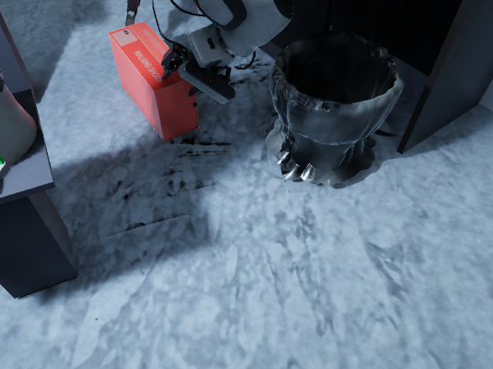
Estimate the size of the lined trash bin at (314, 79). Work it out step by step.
True size ≈ 35.4 cm
Edges: (330, 186), (340, 31)
Size in pixels = √((340 − 330)² + (186 − 31)²) = 155 px
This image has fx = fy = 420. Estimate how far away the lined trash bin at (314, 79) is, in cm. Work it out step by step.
Distance = focal length × true size / size in pixels = 420 × 35.4 / 155 = 95.9 cm
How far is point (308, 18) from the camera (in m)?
1.098
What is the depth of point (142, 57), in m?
1.071
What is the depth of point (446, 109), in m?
1.068
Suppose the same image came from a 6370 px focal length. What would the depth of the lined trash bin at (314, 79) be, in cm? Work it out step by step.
Distance = focal length × true size / size in pixels = 6370 × 35.4 / 155 = 1454.8 cm
